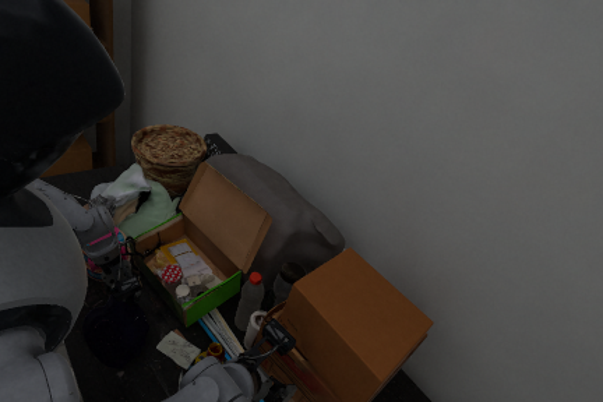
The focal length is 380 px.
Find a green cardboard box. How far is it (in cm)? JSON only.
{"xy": [210, 225], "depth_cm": 119.9}
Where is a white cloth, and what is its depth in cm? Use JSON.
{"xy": [131, 176], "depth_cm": 138.0}
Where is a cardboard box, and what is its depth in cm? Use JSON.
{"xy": [353, 320], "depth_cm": 80.8}
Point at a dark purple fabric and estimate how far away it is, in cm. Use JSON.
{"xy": [112, 328], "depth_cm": 105.0}
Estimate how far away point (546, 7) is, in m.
0.715
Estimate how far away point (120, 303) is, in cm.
110.3
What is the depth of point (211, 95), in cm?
175.1
